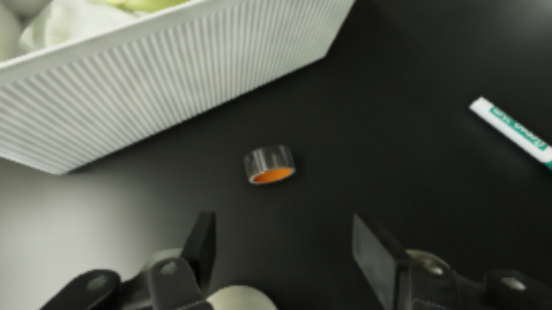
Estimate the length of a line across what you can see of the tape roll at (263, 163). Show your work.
Real size ~ 4.4 cm
Edge pixels: (246, 169), (292, 158)
Size in pixels = sqrt((292 - 246)**2 + (169 - 158)**2) = 47 px
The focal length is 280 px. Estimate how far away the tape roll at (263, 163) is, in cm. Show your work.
Distance = focal length * real size / size in pixels = 280 * 4.4 / 47 = 26.2 cm
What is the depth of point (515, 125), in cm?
31.5
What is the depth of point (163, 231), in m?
0.266
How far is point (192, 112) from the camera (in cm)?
31.4
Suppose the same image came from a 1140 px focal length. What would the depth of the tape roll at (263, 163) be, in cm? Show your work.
Distance = focal length * real size / size in pixels = 1140 * 4.4 / 47 = 106.7 cm
